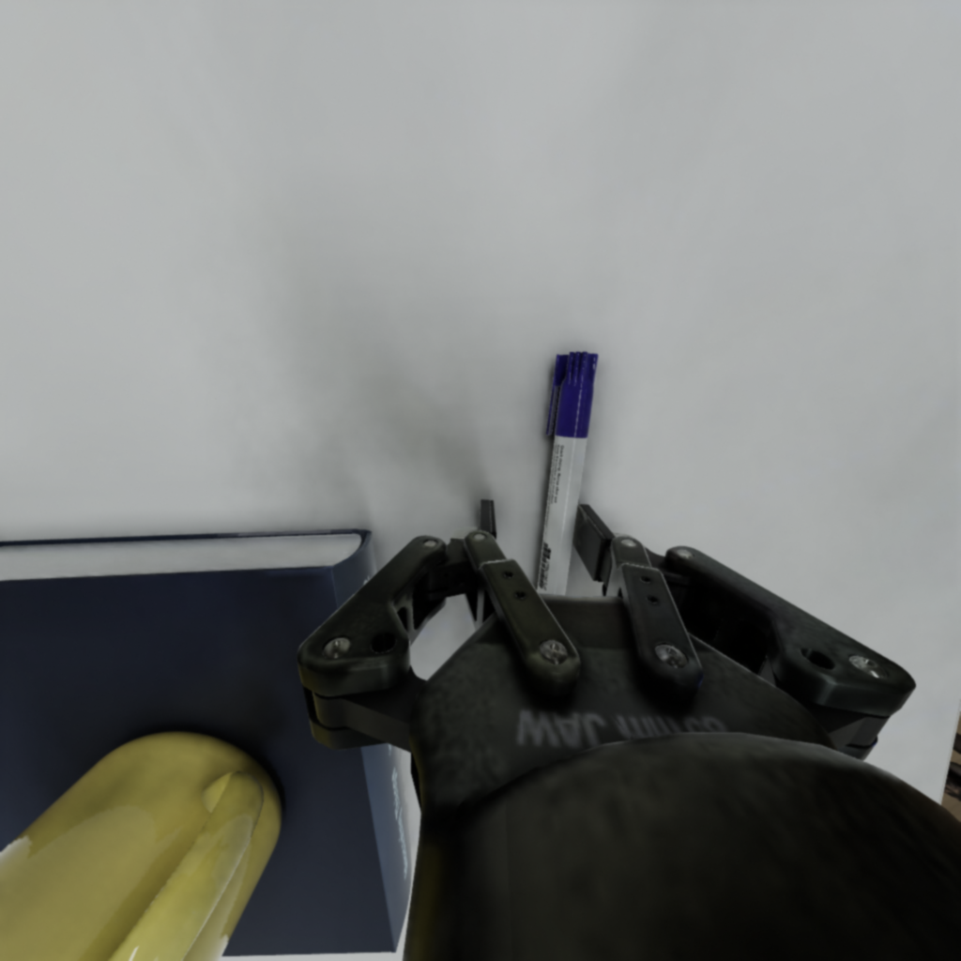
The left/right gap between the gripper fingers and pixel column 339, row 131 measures 8.8 cm left.
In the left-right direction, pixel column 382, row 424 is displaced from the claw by 7.8 cm left.
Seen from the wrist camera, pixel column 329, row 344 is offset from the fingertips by 10.1 cm left.
